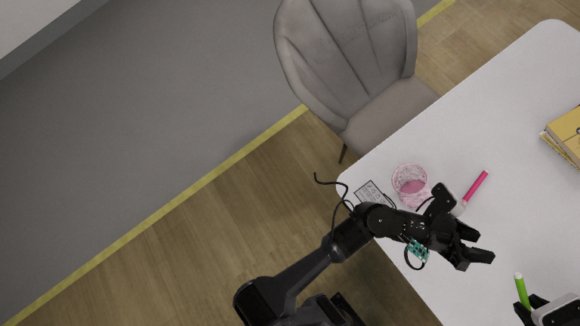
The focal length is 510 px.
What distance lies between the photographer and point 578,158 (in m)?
1.143

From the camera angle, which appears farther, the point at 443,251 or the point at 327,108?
the point at 327,108

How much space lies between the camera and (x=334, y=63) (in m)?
1.691

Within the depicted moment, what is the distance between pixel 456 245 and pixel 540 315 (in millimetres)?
169

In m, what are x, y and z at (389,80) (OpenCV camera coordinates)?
(0.347, -0.289, 1.794)

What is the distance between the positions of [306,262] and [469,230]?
329 mm

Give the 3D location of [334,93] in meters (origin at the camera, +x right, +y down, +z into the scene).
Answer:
(0.149, -0.235, 1.727)

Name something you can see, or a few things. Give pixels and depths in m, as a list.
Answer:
- green marker pen [523,294]: 0.890 m
- pink pen holder [406,195]: 1.205 m
- pink marker pen [465,198]: 1.240 m

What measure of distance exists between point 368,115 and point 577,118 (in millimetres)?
719

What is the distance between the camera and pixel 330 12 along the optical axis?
1617 mm

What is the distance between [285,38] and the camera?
1554 mm

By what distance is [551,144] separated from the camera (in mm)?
1228

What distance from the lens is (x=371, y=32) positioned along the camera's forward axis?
167.5cm

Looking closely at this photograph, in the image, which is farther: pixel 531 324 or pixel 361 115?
pixel 361 115

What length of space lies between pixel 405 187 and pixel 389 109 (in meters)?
0.517

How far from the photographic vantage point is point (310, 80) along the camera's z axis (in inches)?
64.37

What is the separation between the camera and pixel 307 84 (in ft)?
5.290
